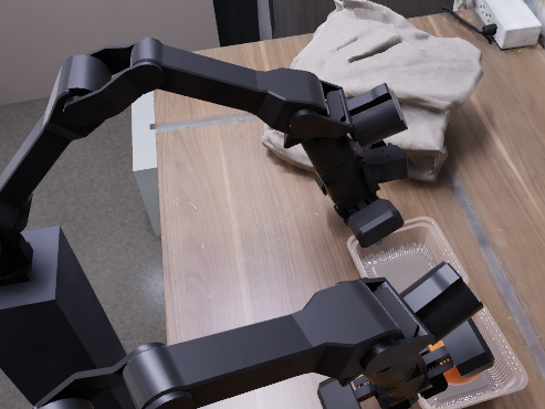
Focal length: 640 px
Estimate the depth separation of the white box at (507,6) relative to the point at (380,293).
A. 25.2 inches B. 54.1 inches
A. 25.2 inches
Between the point at (189,299) and the point at (199,52), which is further from where the shot was taken?
A. the point at (199,52) B. the point at (189,299)
A. the point at (199,52)
Does the point at (395,17) lie beyond 61 inches of the camera?
A. Yes B. No
B. No
Please report the distance between the lens and the point at (462,79).
A. 62.3 inches B. 100.8 inches C. 38.6 inches
C. 38.6 inches
Checking: how far is the point at (55,289) from my camera right now?
A. 56.7 inches B. 36.9 inches C. 24.0 inches
B. 36.9 inches
Let me know the depth of the point at (409,84).
A. 118.0 inches B. 66.6 inches C. 37.6 inches
C. 37.6 inches
